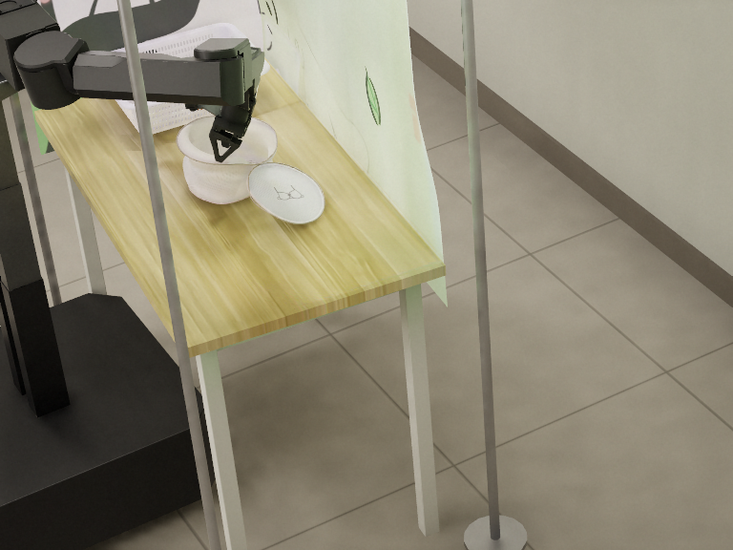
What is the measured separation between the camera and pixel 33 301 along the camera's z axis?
13.873 feet

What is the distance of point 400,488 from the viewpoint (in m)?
4.47

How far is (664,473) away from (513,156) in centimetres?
139.0

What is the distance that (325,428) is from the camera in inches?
183.72

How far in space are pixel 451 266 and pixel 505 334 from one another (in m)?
0.33

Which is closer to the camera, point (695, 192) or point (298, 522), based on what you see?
point (298, 522)

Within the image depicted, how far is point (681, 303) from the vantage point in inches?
194.99

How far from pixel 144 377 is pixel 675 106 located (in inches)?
58.03

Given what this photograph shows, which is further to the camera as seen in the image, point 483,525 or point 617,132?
point 617,132

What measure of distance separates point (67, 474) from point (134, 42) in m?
1.27

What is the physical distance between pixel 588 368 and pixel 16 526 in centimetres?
144.1

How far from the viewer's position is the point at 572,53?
521.8 centimetres

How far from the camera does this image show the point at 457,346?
4.88 m

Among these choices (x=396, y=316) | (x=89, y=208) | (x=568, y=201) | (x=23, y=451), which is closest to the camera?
(x=23, y=451)

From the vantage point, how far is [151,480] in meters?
4.33

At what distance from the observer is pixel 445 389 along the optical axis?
4.75 metres

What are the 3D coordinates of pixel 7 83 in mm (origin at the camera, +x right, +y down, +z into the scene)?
(-718, -383, 3929)

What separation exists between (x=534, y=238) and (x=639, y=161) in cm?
35.2

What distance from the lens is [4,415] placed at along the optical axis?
14.447ft

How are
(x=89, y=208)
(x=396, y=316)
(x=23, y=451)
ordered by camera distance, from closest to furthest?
(x=23, y=451)
(x=89, y=208)
(x=396, y=316)

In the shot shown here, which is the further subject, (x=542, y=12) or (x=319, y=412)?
(x=542, y=12)

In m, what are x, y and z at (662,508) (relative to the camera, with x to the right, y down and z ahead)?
(0.657, 0.517, 4.355)

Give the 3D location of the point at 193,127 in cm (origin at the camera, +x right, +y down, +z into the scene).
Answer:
(-36.8, -31.3, 417.2)
